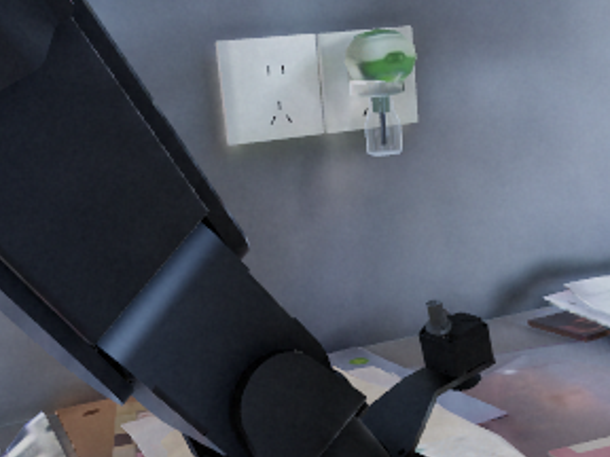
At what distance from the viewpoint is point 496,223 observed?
39.93 inches

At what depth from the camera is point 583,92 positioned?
102.5 cm

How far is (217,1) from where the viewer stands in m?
0.890

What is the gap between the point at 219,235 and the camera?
39.7 cm

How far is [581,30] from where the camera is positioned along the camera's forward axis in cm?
101.3

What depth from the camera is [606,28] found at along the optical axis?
1.023 m

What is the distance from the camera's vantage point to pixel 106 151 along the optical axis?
33.4cm

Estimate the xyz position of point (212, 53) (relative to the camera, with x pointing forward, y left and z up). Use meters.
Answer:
(0.895, 0.074, 0.142)

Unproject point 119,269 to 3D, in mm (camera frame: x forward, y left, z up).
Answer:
(354, 60, -14)

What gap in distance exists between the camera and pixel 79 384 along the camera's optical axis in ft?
2.950

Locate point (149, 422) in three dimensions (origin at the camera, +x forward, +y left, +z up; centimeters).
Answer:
(80.0, 11.6, -14.5)

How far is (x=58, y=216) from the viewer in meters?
0.329
